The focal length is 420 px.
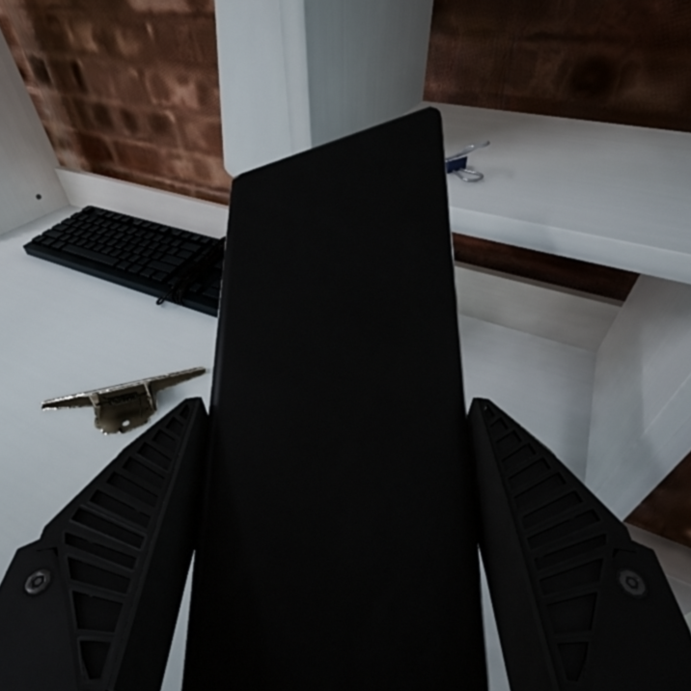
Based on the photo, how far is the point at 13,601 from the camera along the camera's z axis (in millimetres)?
83

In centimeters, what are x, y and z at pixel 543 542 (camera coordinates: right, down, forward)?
(4.3, 4.3, 9.2)

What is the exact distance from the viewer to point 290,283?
0.136 metres

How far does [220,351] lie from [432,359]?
0.064 metres

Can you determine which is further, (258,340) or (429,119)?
(429,119)

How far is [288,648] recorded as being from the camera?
97 millimetres

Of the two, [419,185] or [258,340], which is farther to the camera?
[419,185]

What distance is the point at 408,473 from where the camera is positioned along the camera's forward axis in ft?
0.370

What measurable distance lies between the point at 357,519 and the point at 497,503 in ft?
0.114

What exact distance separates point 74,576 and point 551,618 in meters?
0.096

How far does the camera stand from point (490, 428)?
111 millimetres

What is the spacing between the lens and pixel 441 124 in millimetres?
167

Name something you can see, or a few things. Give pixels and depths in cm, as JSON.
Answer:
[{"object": "blue binder clip", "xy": [455, 166], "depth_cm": 29.4}, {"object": "black case", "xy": [355, 626], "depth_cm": 9.9}, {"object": "black keyboard", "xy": [106, 240], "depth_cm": 68.7}]

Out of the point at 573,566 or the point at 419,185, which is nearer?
the point at 573,566

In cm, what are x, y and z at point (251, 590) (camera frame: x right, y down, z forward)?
(-2.3, 5.9, 10.2)

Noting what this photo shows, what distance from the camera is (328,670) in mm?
96

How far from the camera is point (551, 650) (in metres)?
0.077
